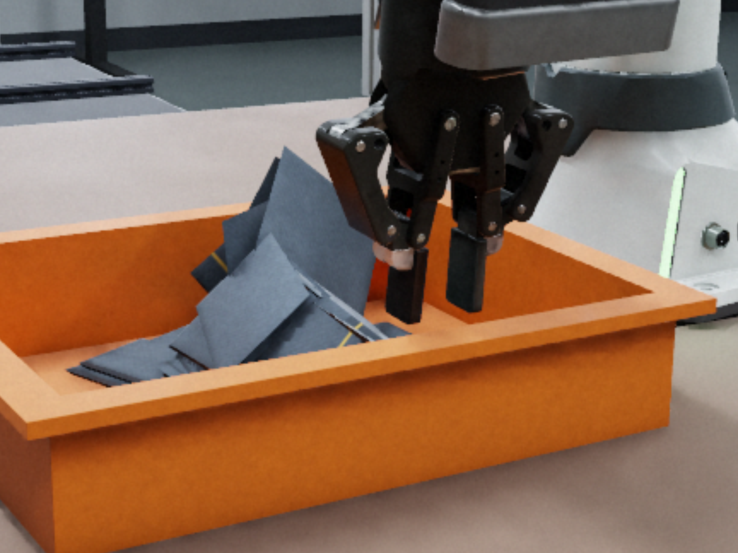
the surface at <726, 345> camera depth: 99.1 cm
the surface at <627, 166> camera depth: 101.8 cm
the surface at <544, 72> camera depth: 104.2 cm
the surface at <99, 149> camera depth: 148.7 cm
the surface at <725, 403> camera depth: 89.8 cm
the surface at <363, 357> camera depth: 74.6 cm
